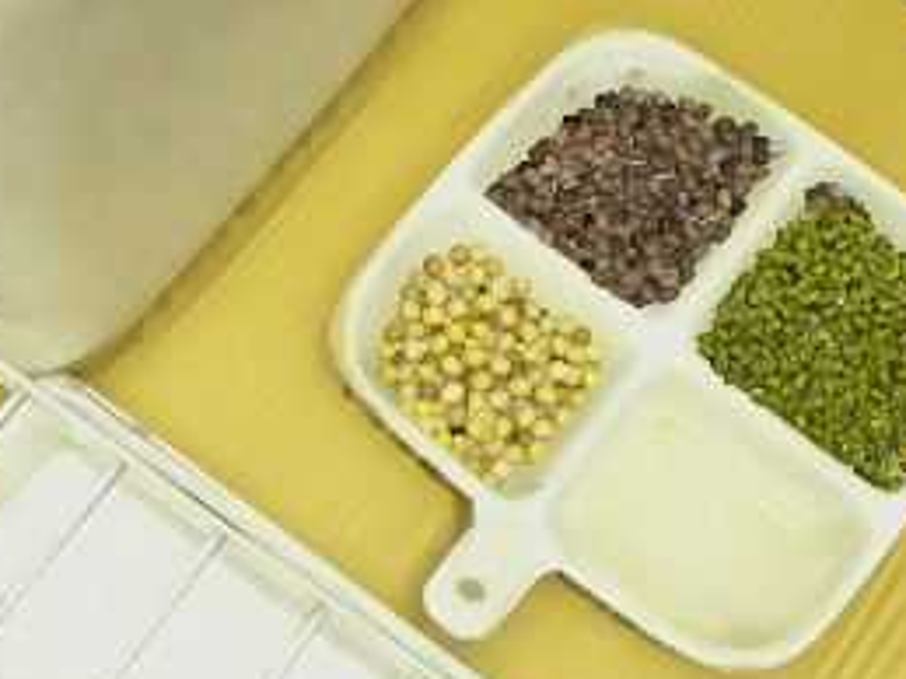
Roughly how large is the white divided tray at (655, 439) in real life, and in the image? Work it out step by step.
Actual size ≈ 16.5 cm
Edge pixels: (402, 218), (881, 559)
Size in the image = √((881 − 402)² + (559 − 218)²) = 588 px
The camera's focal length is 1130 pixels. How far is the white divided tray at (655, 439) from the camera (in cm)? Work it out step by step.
Depth = focal length × actual size ÷ size in the image = 1130 × 16.5 ÷ 588 = 31.7 cm
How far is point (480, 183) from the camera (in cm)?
35.0
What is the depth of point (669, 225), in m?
0.349
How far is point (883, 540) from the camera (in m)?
0.313
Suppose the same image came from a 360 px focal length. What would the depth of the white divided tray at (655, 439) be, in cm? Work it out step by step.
Depth = focal length × actual size ÷ size in the image = 360 × 16.5 ÷ 588 = 10.1 cm
